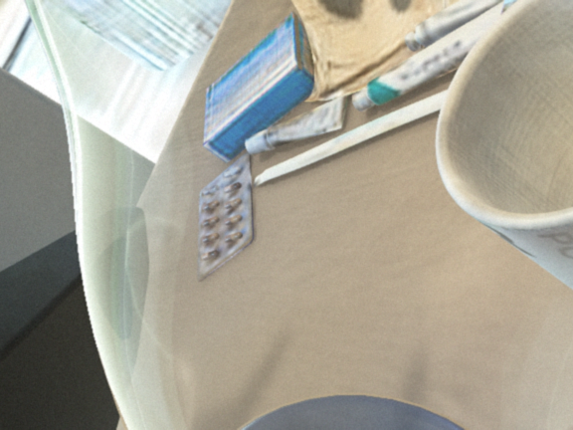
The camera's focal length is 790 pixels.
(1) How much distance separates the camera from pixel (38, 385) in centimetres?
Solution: Approximately 7.3 cm
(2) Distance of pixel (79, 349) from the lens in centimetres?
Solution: Approximately 8.3 cm
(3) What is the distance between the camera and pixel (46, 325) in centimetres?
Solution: Approximately 7.4 cm
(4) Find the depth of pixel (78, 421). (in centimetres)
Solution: Approximately 8.4 cm
